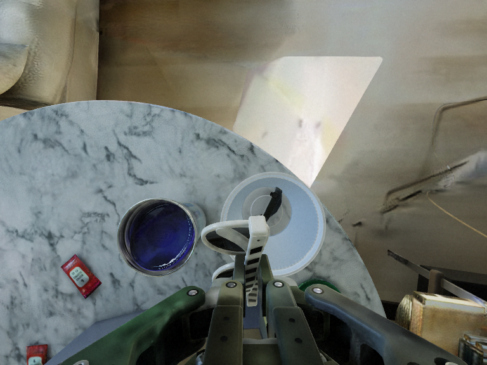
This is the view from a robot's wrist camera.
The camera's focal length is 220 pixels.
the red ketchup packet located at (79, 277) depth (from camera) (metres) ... 0.393
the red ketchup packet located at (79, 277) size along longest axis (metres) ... 0.071
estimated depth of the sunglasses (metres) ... 0.132
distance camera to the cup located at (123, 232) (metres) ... 0.283
